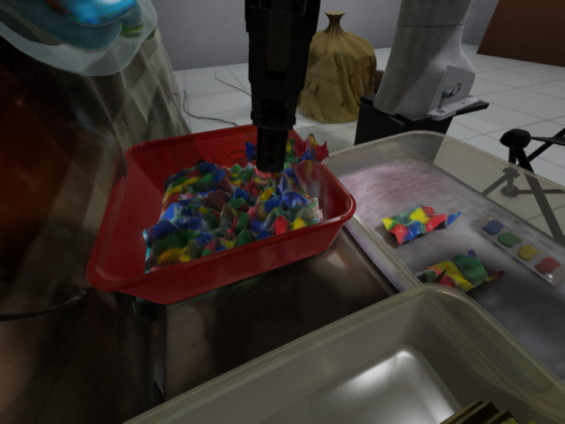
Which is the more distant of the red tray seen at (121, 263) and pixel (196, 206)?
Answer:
Farther: pixel (196, 206)
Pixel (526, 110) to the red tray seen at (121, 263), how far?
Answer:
About 177.0 cm.
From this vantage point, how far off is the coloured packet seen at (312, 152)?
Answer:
18.5 cm or so.
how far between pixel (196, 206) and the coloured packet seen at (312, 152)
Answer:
13.5 cm
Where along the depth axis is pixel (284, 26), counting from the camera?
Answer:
I'd say 8.8 cm.
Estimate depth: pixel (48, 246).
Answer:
Roughly 14.0 cm from the viewpoint.
